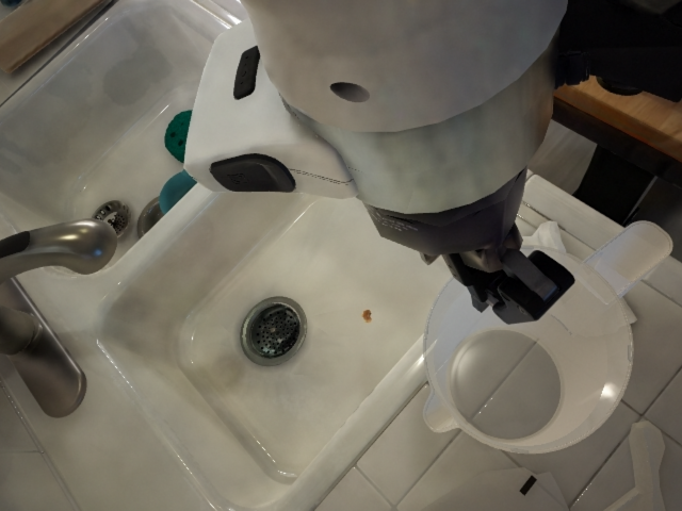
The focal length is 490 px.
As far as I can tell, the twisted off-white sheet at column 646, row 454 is 0.435 m from the camera.
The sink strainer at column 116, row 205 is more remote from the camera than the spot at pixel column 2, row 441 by 0.400 m.
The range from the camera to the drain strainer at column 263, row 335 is 0.816 m.
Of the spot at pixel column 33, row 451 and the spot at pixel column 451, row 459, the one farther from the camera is the spot at pixel column 33, row 451.
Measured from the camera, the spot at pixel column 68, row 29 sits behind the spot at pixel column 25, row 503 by 0.363 m.
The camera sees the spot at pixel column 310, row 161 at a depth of 0.153 m.
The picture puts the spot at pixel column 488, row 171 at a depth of 0.150 m.
